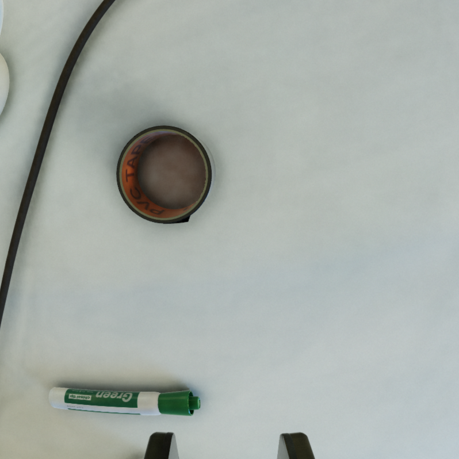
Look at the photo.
To pick up the small black tape roll, how wide is it across? Roughly is fine.
5 cm
What's the length of the vector from the black cable at pixel 25,205 to the green whiteboard marker at pixel 123,405? Roughly is fine.
15 cm
What's the depth of the black cable at pixel 25,205 in this frame? Roughly is fine.
18 cm
Of the green whiteboard marker at pixel 123,405 and the small black tape roll, which lies nearer to the camera?
the small black tape roll
